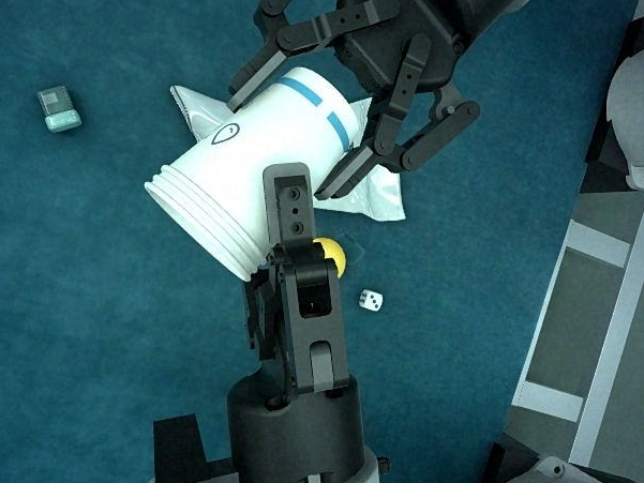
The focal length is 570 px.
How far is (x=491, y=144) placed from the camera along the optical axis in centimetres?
61.4

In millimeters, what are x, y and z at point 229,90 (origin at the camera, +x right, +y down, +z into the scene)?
(-50, -81, 307)

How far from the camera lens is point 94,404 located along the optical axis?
1.668 ft

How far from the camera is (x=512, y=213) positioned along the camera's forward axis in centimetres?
62.6

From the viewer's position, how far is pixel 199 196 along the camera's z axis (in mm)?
268

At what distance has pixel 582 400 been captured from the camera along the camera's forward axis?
4.417ft

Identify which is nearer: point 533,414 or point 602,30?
point 602,30

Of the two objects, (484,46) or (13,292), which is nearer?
(13,292)

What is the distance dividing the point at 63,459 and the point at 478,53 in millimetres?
564

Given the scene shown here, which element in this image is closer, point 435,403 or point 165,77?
point 165,77

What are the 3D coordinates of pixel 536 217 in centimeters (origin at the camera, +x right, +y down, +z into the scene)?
(23.7, -2.6, 63.5)

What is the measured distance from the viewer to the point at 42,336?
493 millimetres

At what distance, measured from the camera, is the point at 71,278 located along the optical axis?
1.633 feet

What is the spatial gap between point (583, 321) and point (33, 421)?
142.0cm

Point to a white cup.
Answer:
(281, 125)

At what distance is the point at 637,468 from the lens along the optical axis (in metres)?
1.624

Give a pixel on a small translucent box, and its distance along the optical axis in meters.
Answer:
(61,108), 0.470 meters

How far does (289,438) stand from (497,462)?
0.415 meters

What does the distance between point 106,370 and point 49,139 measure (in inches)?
8.18
